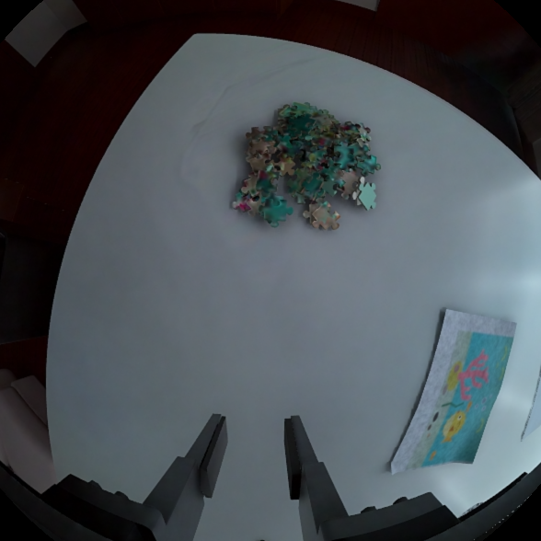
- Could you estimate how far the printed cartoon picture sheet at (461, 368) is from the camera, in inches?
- 5.4 inches
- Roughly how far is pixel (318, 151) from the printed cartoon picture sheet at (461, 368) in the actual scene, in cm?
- 19.6 centimeters
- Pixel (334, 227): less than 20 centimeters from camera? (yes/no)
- yes
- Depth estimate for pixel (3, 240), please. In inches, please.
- 6.5 inches
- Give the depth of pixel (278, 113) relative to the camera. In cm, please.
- 15.0 centimeters
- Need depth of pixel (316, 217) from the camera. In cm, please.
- 14.3 centimeters
